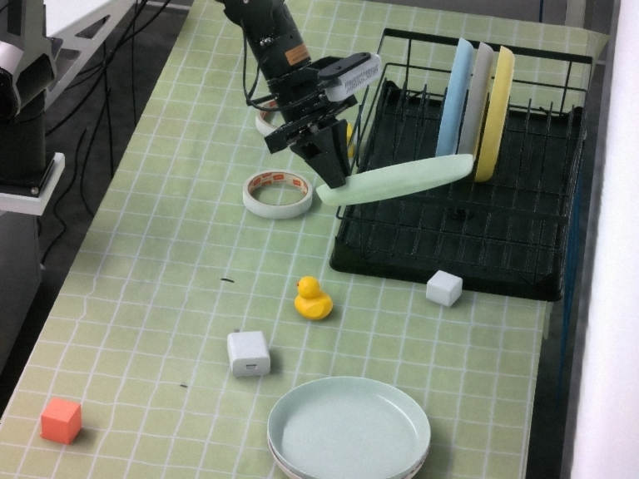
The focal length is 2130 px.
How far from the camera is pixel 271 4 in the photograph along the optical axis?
231.6 cm

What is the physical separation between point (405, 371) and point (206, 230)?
0.373 meters

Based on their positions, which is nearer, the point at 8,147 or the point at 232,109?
the point at 8,147

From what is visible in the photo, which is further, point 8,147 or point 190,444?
point 8,147

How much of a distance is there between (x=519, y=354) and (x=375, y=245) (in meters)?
0.263

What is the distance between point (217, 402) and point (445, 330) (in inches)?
12.27

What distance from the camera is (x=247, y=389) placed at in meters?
2.499

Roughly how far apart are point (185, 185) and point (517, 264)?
46.4 centimetres

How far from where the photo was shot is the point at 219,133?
2951 millimetres

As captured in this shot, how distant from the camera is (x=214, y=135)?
2.947m

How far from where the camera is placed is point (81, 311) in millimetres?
2610

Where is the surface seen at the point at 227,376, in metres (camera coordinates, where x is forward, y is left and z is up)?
(2.518, 0.109, -0.162)

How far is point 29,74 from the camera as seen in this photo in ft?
8.365

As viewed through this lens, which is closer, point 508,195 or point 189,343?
point 189,343

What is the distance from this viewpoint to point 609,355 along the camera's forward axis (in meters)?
1.564

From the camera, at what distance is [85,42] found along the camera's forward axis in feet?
10.112

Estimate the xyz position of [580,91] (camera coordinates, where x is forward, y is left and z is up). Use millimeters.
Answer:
(3082, -378, 214)
